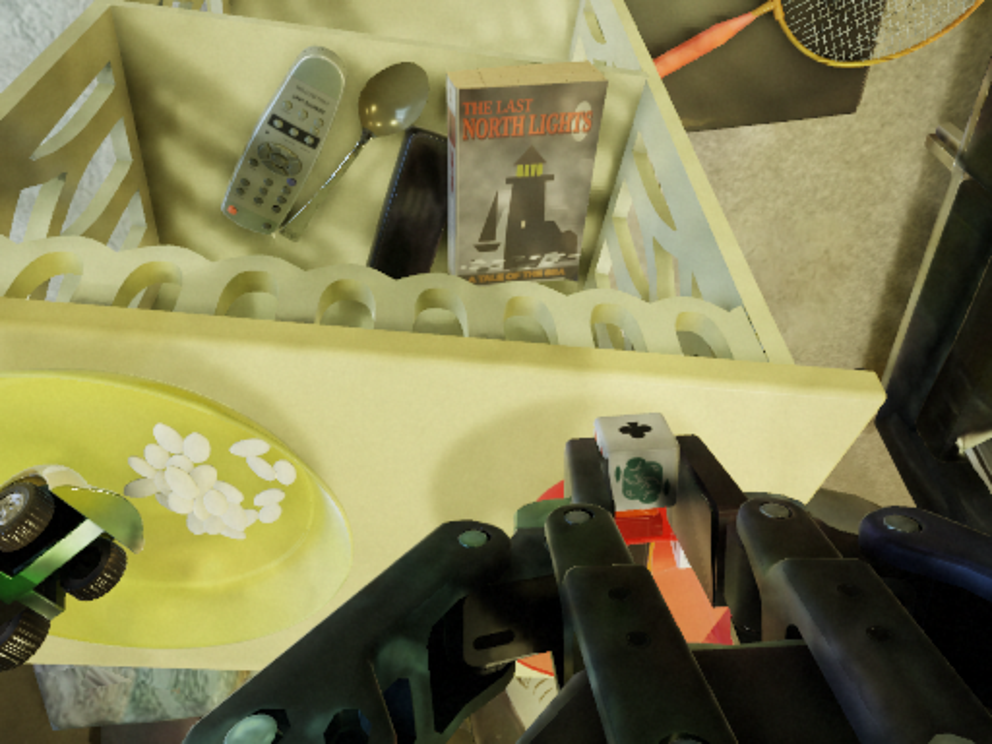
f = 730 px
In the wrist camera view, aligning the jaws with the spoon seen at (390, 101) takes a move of 4.2 inches left and 4.3 inches up.
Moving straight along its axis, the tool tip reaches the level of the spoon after 16.4 inches.
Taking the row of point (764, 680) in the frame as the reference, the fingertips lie above it.
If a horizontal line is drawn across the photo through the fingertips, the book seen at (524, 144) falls above it.
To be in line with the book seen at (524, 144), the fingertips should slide 0.3 inches left.
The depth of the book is 20.6 inches.
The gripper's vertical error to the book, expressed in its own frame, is 3.1 inches up.
